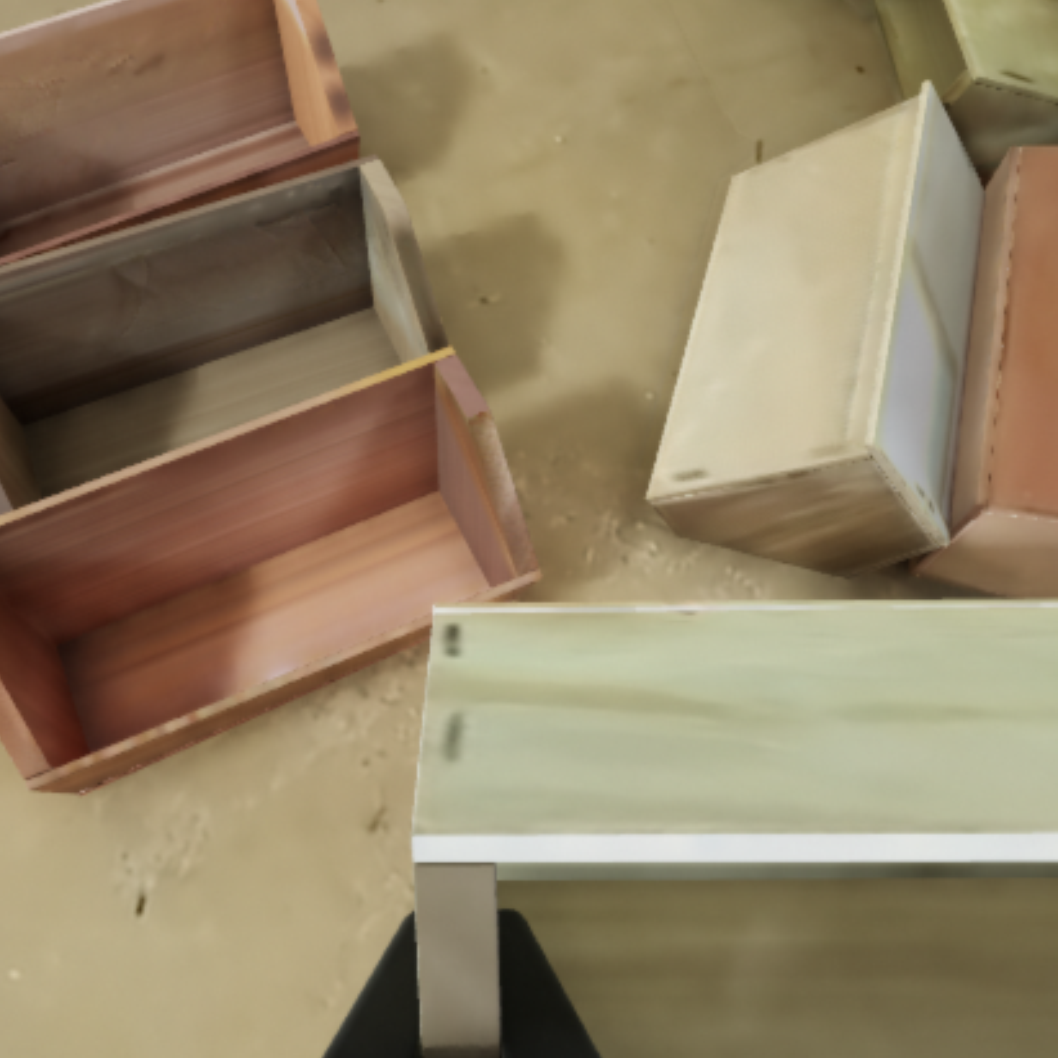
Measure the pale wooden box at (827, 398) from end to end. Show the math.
Real span ≈ 13.2 cm
Edges: (786, 563), (904, 100)
Span in pixels = √((904 - 786)² + (563 - 100)²) = 478 px
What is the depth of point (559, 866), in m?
0.136
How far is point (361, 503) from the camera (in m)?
0.264
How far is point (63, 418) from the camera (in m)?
0.288
